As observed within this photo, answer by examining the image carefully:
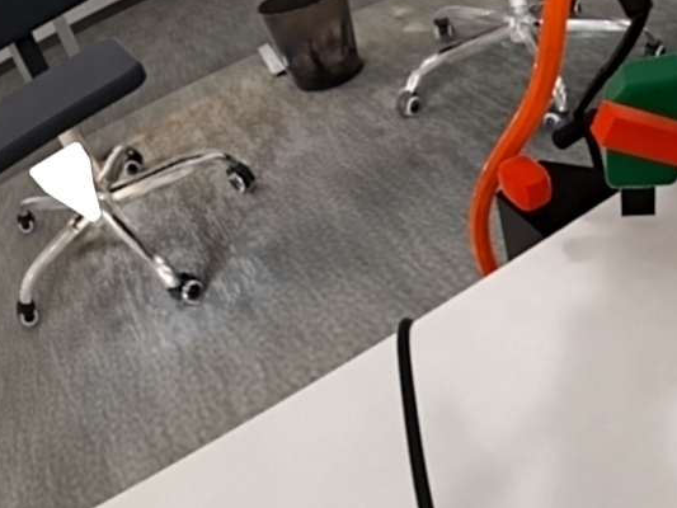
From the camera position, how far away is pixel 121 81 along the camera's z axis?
4.266 ft

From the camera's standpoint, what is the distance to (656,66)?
135 millimetres

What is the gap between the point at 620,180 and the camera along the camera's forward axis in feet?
0.500

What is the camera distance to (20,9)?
4.919ft

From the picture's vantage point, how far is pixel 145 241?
1387 millimetres

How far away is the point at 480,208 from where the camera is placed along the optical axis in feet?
0.691

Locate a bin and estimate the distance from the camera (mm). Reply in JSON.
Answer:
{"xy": [304, 15], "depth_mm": 1791}

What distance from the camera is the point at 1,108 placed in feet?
4.859

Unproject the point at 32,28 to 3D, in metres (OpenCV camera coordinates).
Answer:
(-0.848, -0.592, 1.541)

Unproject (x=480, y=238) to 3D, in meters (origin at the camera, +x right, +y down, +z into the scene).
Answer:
(0.051, -0.006, 0.224)

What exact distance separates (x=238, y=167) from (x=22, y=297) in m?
0.643

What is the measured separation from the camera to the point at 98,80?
1340 mm
